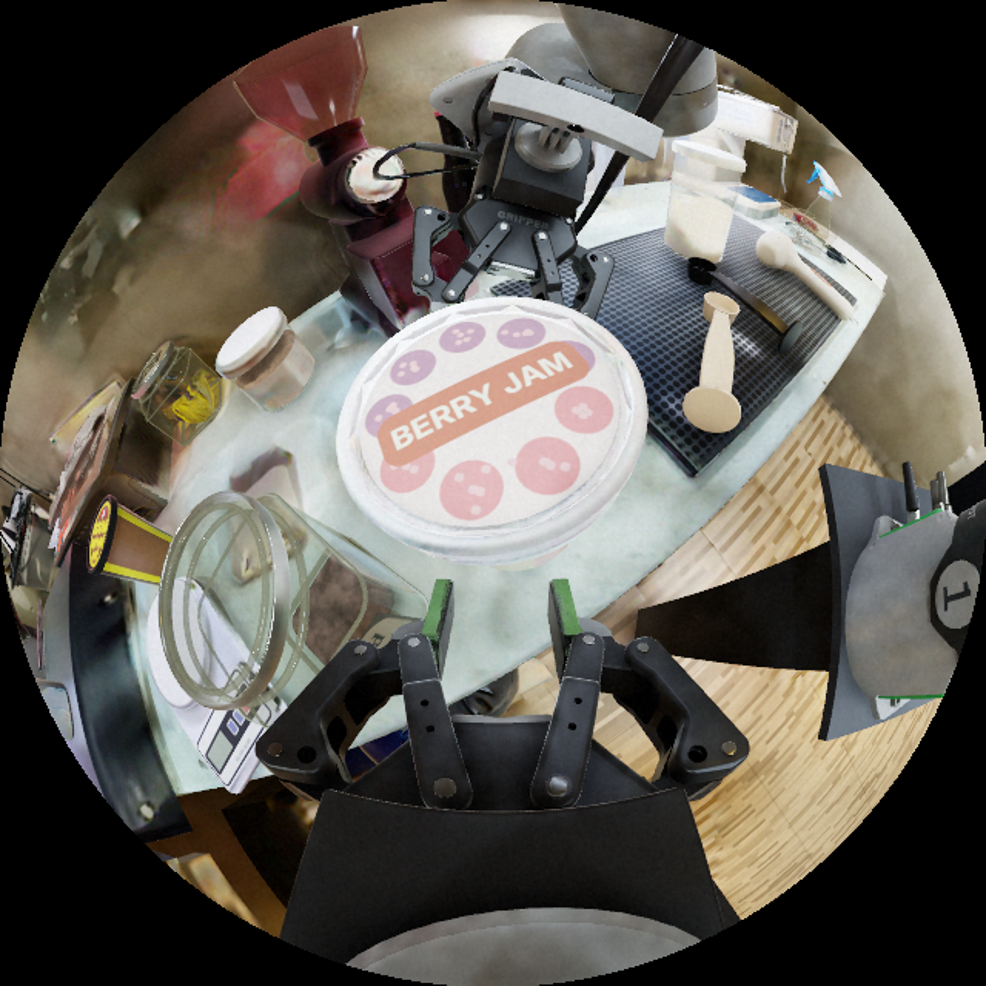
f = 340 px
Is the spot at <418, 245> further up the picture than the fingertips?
Yes.
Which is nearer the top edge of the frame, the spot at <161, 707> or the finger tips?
The finger tips.
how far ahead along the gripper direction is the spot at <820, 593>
55mm.
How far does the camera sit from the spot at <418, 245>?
167mm.
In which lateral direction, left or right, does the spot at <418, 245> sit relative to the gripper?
Left.
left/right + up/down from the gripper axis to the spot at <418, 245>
Left: 51mm, then up: 185mm.
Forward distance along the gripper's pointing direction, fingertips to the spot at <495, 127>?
76mm.
